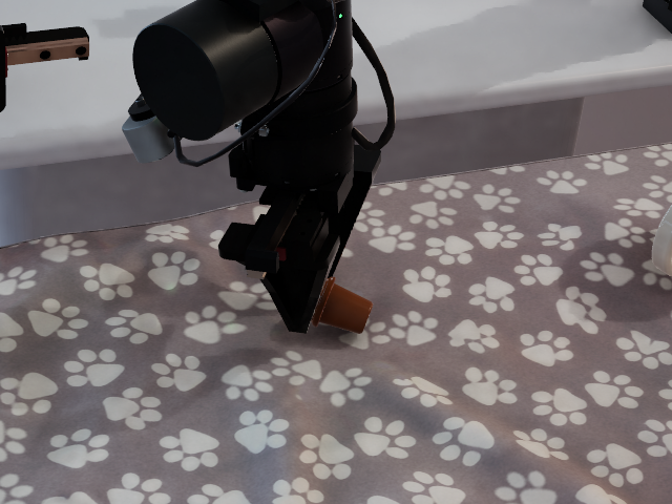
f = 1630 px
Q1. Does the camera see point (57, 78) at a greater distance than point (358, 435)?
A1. yep

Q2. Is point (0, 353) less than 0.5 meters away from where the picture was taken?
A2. nope

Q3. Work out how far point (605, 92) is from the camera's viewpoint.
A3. 1.187 meters

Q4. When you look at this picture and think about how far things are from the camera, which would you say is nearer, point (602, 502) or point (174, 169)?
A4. point (602, 502)

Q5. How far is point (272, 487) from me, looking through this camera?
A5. 0.827 meters

